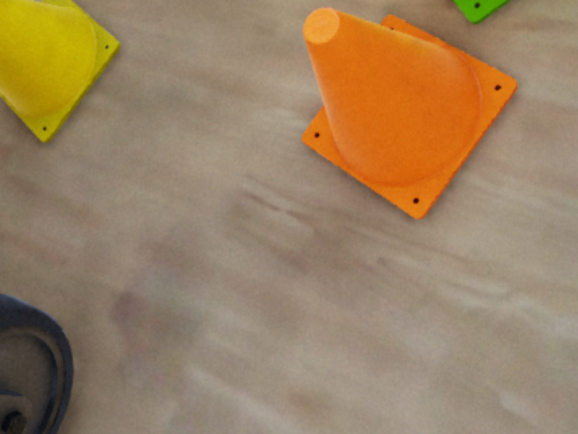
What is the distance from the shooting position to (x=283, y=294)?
0.71 metres

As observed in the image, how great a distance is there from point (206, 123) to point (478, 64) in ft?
0.81

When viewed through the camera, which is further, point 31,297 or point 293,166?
point 31,297

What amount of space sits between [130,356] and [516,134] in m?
0.38

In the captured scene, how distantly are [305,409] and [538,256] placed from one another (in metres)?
0.21

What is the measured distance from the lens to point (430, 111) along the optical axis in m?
0.63

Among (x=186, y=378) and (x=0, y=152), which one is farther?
(x=0, y=152)

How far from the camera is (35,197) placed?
85.2 centimetres

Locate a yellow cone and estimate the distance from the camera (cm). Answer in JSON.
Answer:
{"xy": [31, 41], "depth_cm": 79.9}

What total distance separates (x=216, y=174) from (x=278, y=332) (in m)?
0.15

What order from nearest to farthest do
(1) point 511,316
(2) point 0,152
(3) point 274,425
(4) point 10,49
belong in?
(1) point 511,316, (3) point 274,425, (4) point 10,49, (2) point 0,152

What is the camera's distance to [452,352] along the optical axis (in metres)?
0.65

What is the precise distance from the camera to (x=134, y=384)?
2.473 ft

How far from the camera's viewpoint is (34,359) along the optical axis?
0.70m

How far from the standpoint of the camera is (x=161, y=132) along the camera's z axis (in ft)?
2.64

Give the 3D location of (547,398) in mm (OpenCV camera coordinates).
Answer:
(175, 124, 614)

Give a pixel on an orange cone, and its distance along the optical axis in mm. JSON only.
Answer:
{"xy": [394, 121], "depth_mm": 619}

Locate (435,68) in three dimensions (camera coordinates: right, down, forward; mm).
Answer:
(105, -107, 632)

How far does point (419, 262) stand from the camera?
2.206ft
